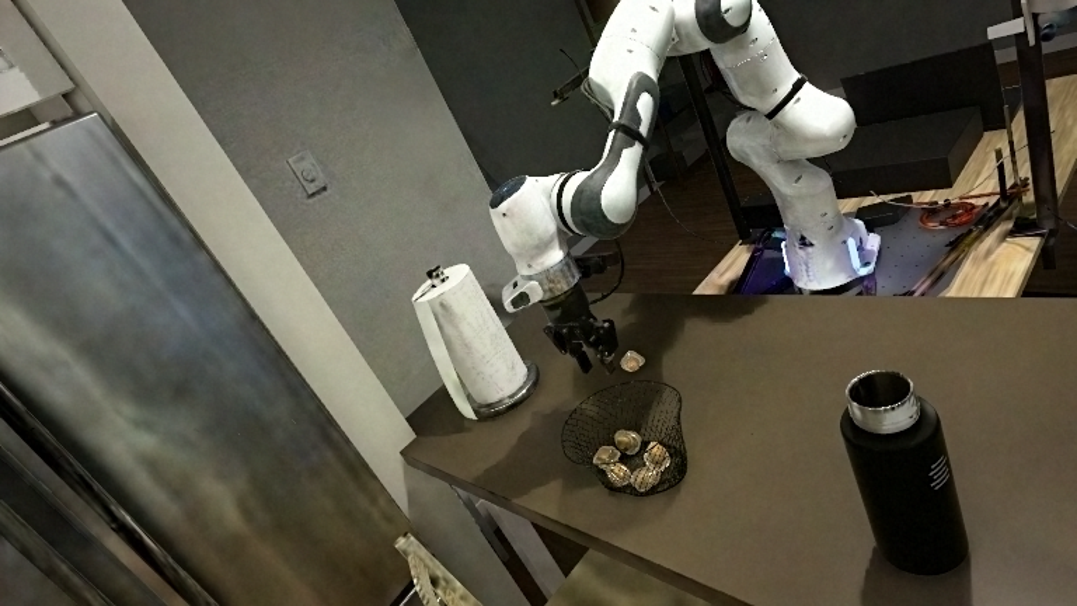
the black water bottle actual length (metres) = 0.23
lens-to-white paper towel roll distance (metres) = 1.26
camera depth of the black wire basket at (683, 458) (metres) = 0.93
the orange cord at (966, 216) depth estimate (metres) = 1.30
